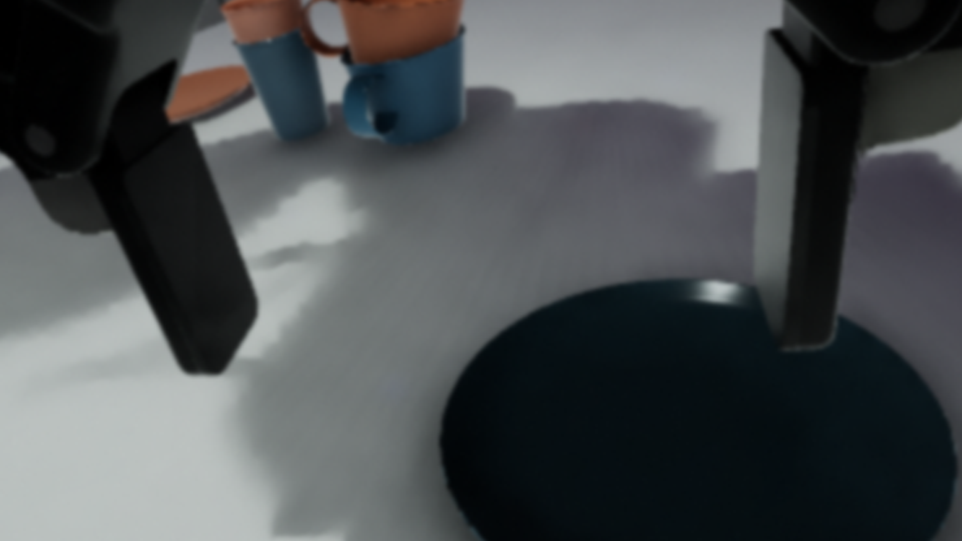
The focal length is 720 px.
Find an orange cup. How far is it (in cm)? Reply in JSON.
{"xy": [258, 16], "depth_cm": 33.7}
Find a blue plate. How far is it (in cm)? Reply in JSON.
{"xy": [807, 464], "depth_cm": 14.2}
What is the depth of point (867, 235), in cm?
20.1
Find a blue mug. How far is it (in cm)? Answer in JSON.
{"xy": [388, 89], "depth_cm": 31.6}
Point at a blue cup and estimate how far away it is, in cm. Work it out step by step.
Location: (284, 74)
Endpoints: (270, 39), (315, 134)
Size in the image = sqrt((315 - 270)**2 + (134 - 39)**2) = 105 px
Physical size ~ 5.3 cm
Distance from the camera = focal length * physical size / size in the image = 720 * 5.3 / 105 = 36.3 cm
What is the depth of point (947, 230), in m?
0.195
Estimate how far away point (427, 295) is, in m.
0.227
